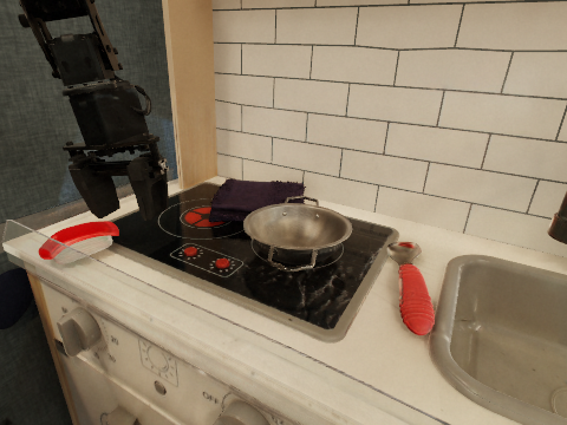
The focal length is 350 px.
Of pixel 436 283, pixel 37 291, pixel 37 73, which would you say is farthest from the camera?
pixel 37 73

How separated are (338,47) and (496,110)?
0.569 feet

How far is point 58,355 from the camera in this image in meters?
0.39

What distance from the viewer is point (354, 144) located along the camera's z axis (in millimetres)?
423

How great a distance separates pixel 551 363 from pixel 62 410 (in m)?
0.64

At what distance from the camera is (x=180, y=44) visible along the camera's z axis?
0.42m

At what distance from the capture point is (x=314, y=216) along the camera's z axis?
14.48 inches

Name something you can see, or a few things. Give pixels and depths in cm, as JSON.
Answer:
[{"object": "spoon", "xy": [403, 252], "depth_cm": 34.9}, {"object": "silver metal wok", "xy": [268, 229], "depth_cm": 35.8}, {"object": "oven knob", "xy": [75, 328], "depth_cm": 31.0}]

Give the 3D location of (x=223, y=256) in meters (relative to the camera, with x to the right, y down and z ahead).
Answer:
(-0.055, 0.041, 0.325)

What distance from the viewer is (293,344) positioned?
237 millimetres

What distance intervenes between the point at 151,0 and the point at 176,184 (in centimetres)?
27.2

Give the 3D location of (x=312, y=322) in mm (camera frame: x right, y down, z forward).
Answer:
(20, 78, 250)

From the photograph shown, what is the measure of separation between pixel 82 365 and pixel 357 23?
0.46m

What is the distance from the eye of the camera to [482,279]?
1.130 feet

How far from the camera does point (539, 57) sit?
1.037 ft

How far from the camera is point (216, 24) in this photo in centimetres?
45.5

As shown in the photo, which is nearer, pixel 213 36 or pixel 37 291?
pixel 37 291

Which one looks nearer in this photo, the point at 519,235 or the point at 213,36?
the point at 519,235
